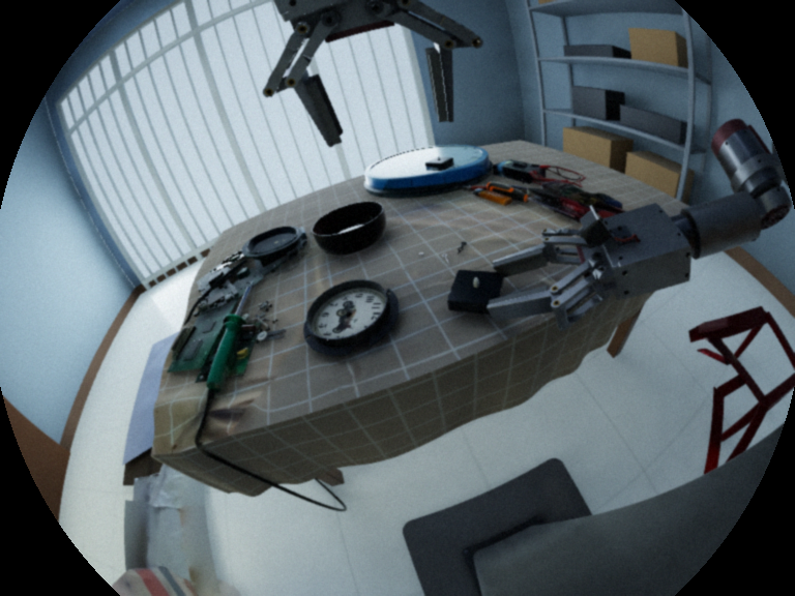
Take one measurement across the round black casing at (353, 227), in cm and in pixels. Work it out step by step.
Physical size: about 12.6 cm
Endpoints: (315, 240), (385, 217)
Apparent size = sqrt((385 - 315)^2 + (240 - 217)^2) = 74 px
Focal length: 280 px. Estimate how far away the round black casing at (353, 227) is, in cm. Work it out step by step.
Depth = focal length * physical size / apparent size = 280 * 12.6 / 74 = 47.7 cm
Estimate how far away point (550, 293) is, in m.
0.23
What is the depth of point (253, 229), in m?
0.73
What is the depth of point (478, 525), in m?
0.47
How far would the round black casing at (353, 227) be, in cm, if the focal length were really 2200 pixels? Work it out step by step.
Depth = focal length * physical size / apparent size = 2200 * 12.6 / 74 = 374.6 cm
